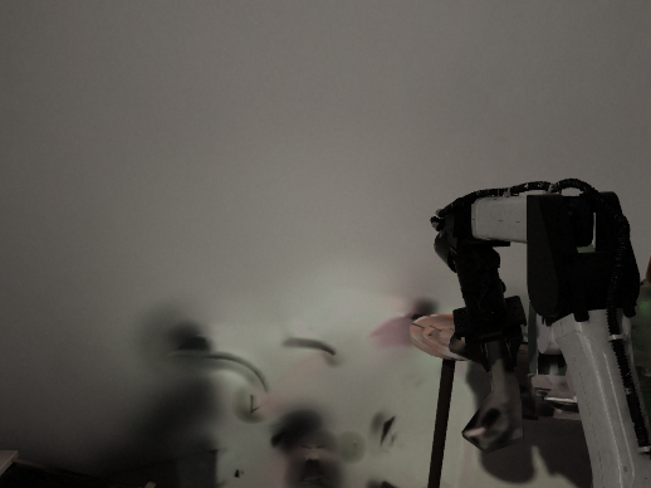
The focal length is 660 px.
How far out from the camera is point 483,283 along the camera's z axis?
0.894 metres

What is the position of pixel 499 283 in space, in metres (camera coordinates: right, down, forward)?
(0.246, 0.056, 0.919)

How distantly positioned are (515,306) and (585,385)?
33.3cm

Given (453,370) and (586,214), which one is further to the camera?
(453,370)

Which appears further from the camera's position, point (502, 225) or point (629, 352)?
point (502, 225)

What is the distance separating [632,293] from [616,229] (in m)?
0.068

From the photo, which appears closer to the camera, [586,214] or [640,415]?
[640,415]

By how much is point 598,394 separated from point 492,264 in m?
0.302

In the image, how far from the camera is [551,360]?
3.358 ft

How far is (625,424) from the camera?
0.584 metres

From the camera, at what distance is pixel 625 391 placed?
59.4cm

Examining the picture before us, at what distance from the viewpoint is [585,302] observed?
24.38 inches

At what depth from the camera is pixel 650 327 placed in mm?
871

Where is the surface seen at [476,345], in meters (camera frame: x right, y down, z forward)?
(0.220, 0.146, 0.942)

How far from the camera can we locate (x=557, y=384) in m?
0.933

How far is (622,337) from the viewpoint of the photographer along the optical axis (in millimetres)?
603
